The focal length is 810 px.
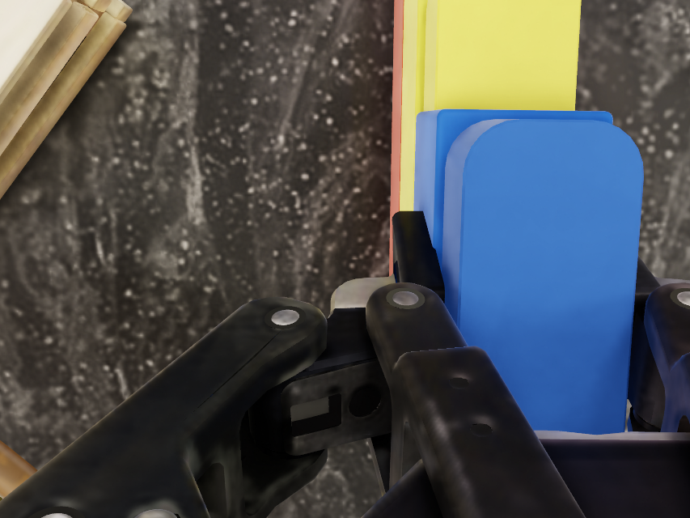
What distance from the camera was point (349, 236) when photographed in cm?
26.7

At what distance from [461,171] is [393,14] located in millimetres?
142

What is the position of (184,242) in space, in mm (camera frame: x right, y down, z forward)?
(-53, -5, 266)

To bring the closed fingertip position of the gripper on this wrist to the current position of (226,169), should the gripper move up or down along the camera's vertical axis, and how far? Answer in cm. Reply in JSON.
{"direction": "up", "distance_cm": 2.8}

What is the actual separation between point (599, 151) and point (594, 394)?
39 millimetres

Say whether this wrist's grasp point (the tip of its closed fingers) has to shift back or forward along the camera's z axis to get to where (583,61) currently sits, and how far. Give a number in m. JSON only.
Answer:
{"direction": "forward", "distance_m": 0.087}

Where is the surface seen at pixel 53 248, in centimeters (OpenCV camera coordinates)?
(-9.5, -0.4, 26.6)

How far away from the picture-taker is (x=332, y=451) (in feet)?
0.920

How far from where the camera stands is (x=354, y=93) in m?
0.259

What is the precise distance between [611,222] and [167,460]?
0.251 ft

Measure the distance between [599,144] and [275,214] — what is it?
0.505 feet

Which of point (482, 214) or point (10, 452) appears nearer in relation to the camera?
point (482, 214)

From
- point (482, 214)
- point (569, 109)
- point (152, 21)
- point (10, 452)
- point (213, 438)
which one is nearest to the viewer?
point (213, 438)

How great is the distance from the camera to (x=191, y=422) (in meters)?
0.096

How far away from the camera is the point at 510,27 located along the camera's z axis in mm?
158

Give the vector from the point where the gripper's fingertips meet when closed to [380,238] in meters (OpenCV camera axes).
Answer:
(-0.020, -0.006, 0.096)

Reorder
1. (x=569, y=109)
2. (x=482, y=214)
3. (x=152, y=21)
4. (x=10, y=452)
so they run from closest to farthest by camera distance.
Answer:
1. (x=482, y=214)
2. (x=569, y=109)
3. (x=10, y=452)
4. (x=152, y=21)

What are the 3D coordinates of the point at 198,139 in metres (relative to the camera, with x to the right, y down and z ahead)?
(-0.047, -0.038, 0.260)

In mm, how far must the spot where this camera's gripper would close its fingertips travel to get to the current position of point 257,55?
121

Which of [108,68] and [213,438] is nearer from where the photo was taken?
[213,438]

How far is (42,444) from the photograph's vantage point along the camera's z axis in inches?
10.96

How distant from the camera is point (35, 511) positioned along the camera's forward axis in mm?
82

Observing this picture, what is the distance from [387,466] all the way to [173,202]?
0.162m

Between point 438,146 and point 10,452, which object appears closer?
point 438,146

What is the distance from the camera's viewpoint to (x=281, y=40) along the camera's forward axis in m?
0.255

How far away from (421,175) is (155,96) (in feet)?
0.404

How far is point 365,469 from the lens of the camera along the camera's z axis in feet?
0.925
